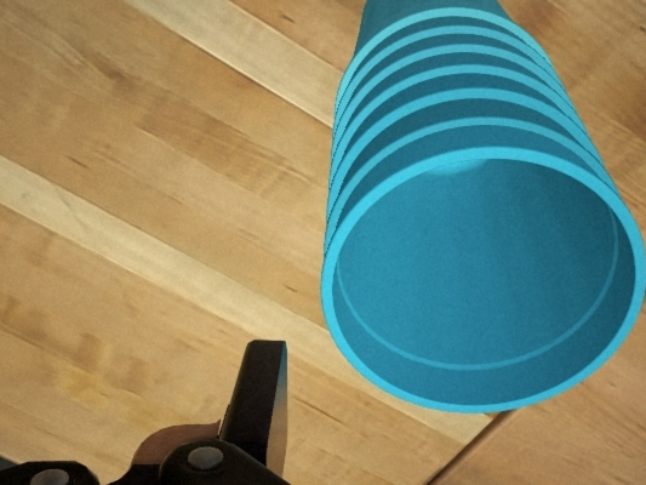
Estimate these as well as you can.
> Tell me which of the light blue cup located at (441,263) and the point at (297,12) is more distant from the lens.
point at (297,12)
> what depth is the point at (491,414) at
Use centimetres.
51.2
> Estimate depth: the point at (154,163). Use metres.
0.433
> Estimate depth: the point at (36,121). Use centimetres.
42.4
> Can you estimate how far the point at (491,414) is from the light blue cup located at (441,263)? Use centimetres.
27.0
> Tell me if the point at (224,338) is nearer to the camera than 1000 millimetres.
yes
